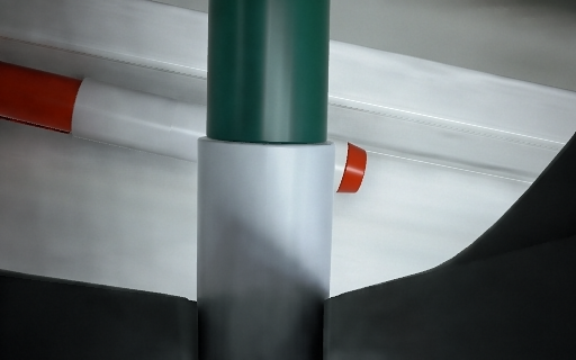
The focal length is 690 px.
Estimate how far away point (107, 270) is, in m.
0.206
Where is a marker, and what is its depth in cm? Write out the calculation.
Location: (111, 125)
Opposite edges: (132, 149), (146, 92)
Span in pixels = √((146 - 132)² + (149 - 92)²) = 59 px
True span ≈ 1.9 cm
Distance from the camera = focal length × true span / span in pixels = 690 × 1.9 / 59 = 22.2 cm
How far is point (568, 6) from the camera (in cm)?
58.7
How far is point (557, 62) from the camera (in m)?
0.653
